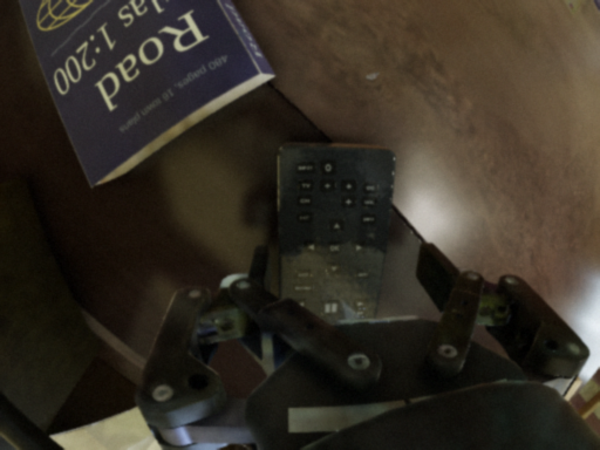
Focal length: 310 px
**Question:** Shift the hand to face the point at [408, 32]: how much over and up or down?
(A) left 4.0 centimetres, up 13.0 centimetres (B) right 4.0 centimetres, down 13.0 centimetres (C) left 4.0 centimetres, down 13.0 centimetres (D) right 4.0 centimetres, up 13.0 centimetres
**Answer:** (D) right 4.0 centimetres, up 13.0 centimetres

**Question:** gripper cam: up or down to line up with the point at [511, 177]?
(A) down (B) up
**Answer:** (B) up

**Question:** How far left or right should I steer the arm to line up with the point at [511, 177]?
(A) right 12.5 centimetres (B) left 12.5 centimetres
**Answer:** (A) right 12.5 centimetres

**Question:** What forward advance puts the fingertips level with the point at [408, 32]?
(A) 1.0 centimetres (B) 0.2 centimetres (C) 0.5 centimetres (D) 2.2 centimetres
**Answer:** (D) 2.2 centimetres

